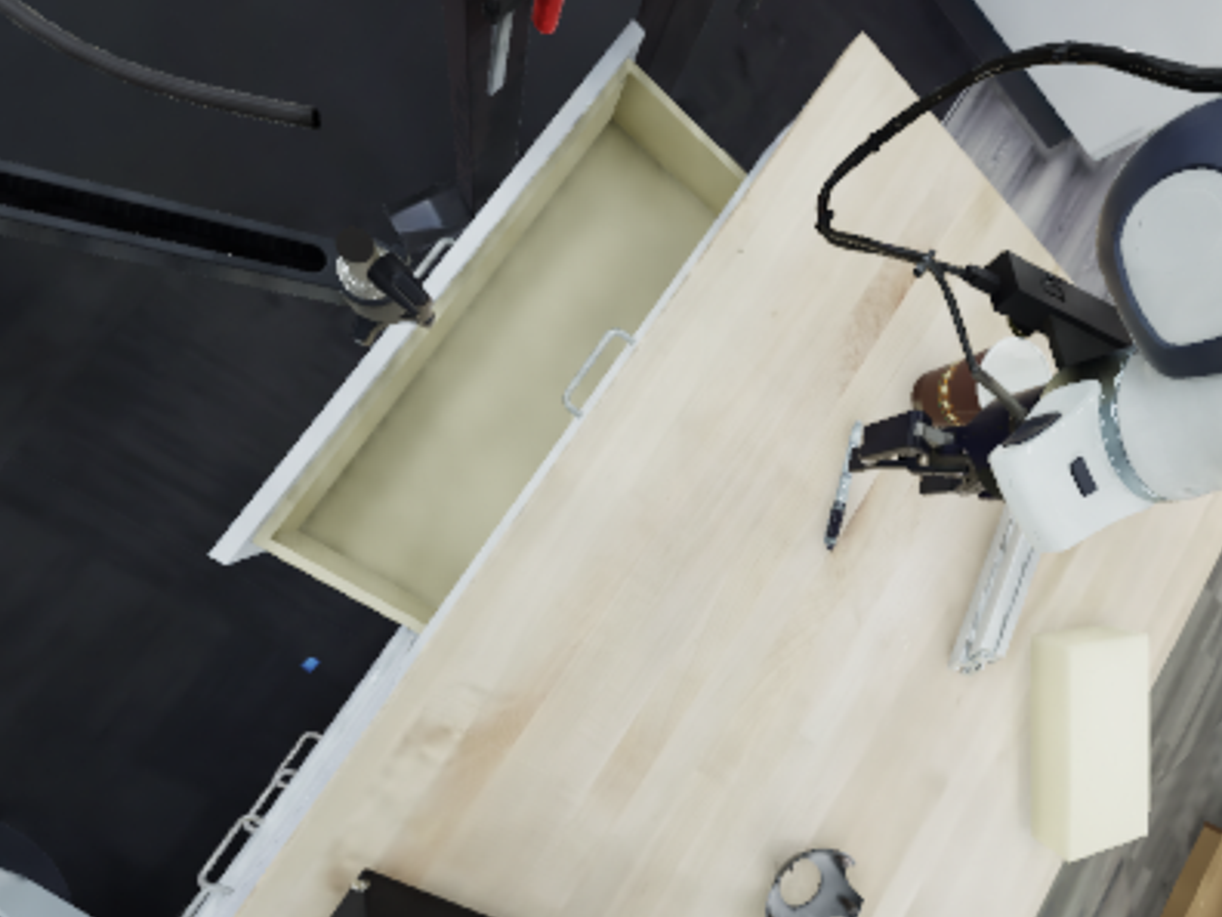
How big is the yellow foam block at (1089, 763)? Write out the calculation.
Actual span ≈ 26.8 cm
Edges: (1089, 626), (1089, 854)
Span in pixels = 854 - 626 = 228 px
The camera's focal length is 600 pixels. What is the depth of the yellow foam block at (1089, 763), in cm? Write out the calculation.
Depth = focal length × actual span / span in pixels = 600 × 26.8 / 228 = 70.5 cm
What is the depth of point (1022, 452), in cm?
31.5
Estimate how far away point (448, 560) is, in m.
0.79
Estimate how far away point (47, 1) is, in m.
1.04
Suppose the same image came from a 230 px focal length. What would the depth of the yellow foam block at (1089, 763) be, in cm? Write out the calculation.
Depth = focal length × actual span / span in pixels = 230 × 26.8 / 228 = 27.0 cm
